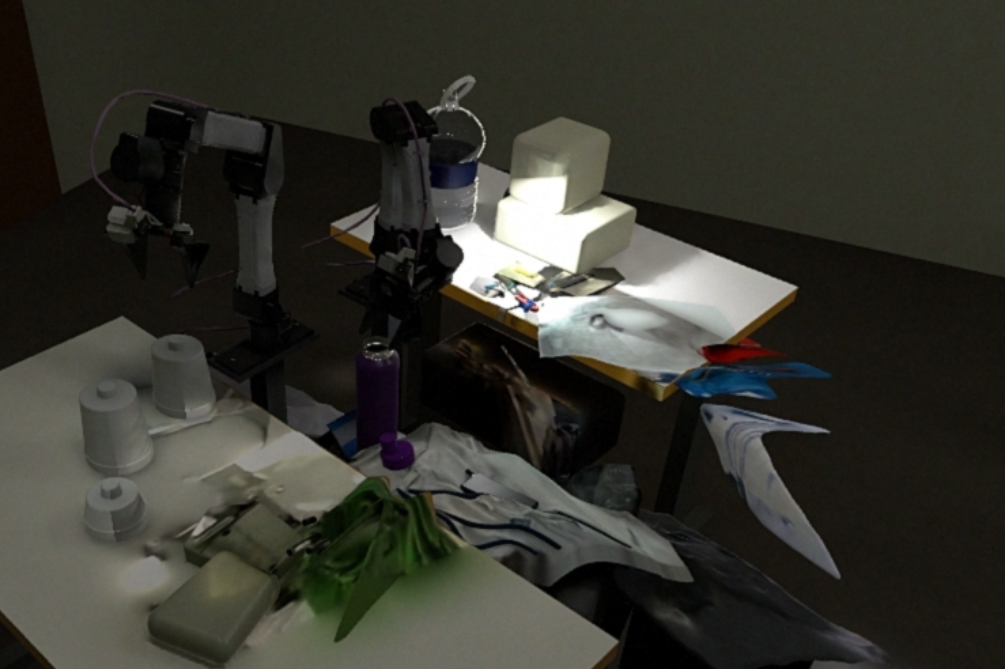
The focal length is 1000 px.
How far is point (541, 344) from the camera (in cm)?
207.8
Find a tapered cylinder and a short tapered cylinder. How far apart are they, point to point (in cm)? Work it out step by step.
Tapered cylinder: at (117, 445), depth ≈ 174.8 cm
Short tapered cylinder: at (125, 505), depth ≈ 163.1 cm
Difference in the image plane ≈ 10.6 cm
Depth difference = 174.8 - 163.1 = 11.7 cm
Total distance = sqrt(difference in the image plane^2 + depth difference^2) = sqrt(10.6^2 + 11.7^2) = 15.8 cm
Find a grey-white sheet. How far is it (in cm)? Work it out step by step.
Pixel: (679, 333)
Edge pixels: (538, 326), (730, 338)
Size in pixels = sqrt((730 - 538)^2 + (338 - 326)^2) = 192 px
True size ≈ 40.0 cm
Distance from the camera = focal length * true size / size in pixels = 1000 * 40.0 / 192 = 208.3 cm
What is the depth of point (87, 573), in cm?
159.9
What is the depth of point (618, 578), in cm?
210.0
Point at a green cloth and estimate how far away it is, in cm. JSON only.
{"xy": [390, 554], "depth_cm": 161.7}
